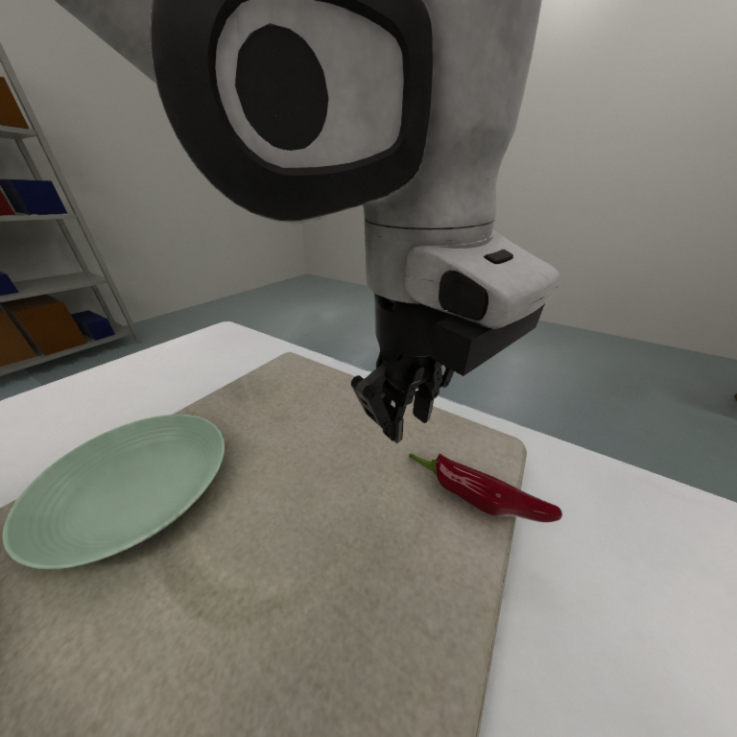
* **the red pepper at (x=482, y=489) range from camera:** 304 mm
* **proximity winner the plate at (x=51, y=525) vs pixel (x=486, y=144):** pixel (x=486, y=144)
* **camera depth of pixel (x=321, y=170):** 114 mm
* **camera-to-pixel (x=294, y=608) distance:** 239 mm
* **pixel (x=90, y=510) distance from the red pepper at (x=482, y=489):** 436 mm
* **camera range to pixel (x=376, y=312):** 221 mm
